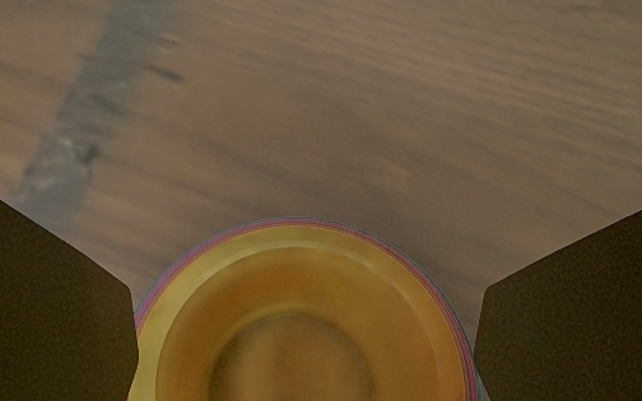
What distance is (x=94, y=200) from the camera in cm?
17.2

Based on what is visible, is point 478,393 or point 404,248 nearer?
point 478,393

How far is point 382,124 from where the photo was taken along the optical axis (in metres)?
0.187

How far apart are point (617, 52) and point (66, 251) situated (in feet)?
0.646

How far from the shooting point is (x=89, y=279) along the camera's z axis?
57mm

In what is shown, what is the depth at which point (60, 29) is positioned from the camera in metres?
0.191

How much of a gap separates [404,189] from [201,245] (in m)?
0.078

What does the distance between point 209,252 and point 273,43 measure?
0.353 ft

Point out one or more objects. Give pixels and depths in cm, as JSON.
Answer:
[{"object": "yellow stacking cup", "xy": [270, 399], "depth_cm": 13.2}]

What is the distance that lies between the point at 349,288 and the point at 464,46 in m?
0.113

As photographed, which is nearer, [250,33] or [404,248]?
[404,248]

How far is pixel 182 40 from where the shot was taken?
0.633 feet

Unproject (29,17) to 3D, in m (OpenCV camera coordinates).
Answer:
(-0.096, -0.060, 0.192)

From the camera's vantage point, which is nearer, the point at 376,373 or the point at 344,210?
the point at 376,373

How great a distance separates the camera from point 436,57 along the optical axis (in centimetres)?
19.6

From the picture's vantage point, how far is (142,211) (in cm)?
17.2

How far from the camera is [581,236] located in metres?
0.178

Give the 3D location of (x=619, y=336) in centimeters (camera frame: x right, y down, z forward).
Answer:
(2.3, 1.1, 4.8)
